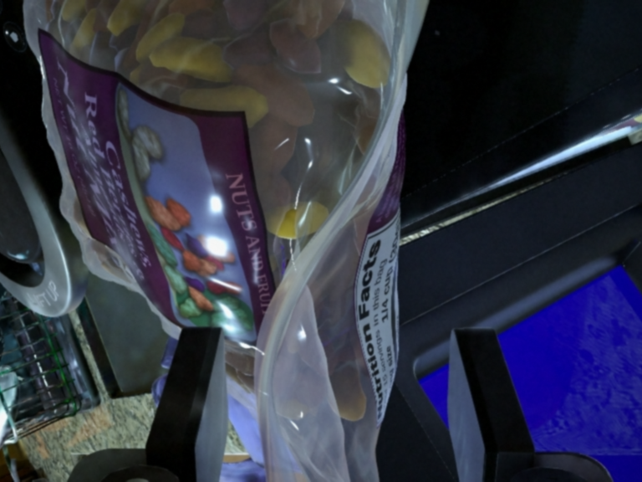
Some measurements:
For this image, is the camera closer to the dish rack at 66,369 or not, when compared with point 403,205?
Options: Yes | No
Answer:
No
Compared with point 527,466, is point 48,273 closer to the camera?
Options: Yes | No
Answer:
No
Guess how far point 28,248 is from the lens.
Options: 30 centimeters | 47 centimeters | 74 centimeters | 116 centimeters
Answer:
47 centimeters
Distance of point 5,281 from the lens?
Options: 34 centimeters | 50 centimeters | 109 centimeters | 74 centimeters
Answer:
50 centimeters
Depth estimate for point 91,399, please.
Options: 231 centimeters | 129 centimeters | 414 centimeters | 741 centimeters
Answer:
129 centimeters
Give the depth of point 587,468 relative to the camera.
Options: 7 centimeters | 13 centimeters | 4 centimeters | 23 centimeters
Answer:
13 centimeters
